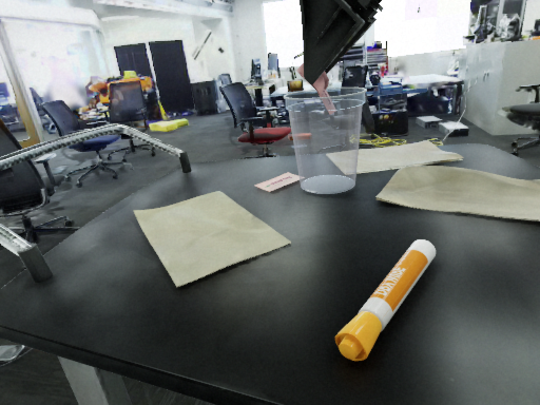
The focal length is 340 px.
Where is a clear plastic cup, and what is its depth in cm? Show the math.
Pixel: (329, 119)
Endpoints: (325, 97), (325, 195)
Span in pixels = 195 − 97 = 98 px
Actual span ≈ 11.1 cm
Depth = focal length × actual span / span in pixels = 340 × 11.1 / 98 = 38.5 cm
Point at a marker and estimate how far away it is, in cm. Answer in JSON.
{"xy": [412, 263], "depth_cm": 23.5}
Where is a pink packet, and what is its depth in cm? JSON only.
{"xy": [320, 84], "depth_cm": 36.8}
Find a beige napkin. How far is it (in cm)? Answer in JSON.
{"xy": [232, 233], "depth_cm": 33.3}
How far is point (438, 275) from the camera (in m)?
0.25
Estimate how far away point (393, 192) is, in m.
0.38
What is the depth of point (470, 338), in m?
0.19
